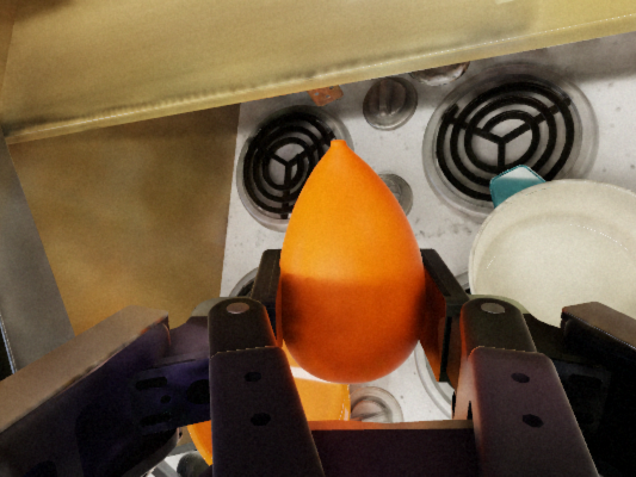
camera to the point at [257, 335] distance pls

0.084 m

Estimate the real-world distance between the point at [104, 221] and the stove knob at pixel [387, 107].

0.261 m

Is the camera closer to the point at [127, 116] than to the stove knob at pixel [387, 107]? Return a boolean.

True

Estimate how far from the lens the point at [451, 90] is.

0.420 m

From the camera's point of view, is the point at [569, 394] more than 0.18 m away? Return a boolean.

False

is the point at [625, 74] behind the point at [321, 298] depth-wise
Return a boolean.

True

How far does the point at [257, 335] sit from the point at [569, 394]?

0.060 m

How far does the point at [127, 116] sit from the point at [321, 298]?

0.183 m

